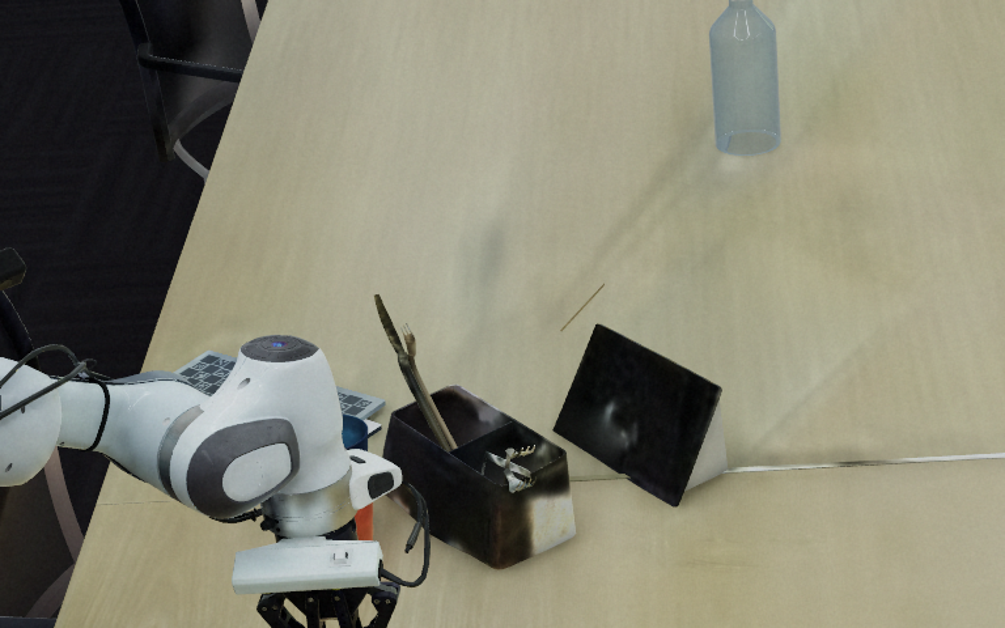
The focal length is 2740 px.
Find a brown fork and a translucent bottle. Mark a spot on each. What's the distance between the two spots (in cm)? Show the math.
Brown fork: pixel (412, 344), depth ≈ 322.5 cm
Translucent bottle: pixel (740, 88), depth ≈ 400.6 cm
Gap across the image ≈ 58.2 cm
Depth gap = 400.6 - 322.5 = 78.1 cm
Total distance = √(gap across the image² + depth gap²) = √(58.2² + 78.1²) = 97.4 cm
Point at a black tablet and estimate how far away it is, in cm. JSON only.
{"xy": [643, 416], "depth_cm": 324.5}
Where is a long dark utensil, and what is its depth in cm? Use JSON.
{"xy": [424, 404], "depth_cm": 322.7}
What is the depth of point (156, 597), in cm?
311.5
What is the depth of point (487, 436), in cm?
316.7
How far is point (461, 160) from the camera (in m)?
4.136
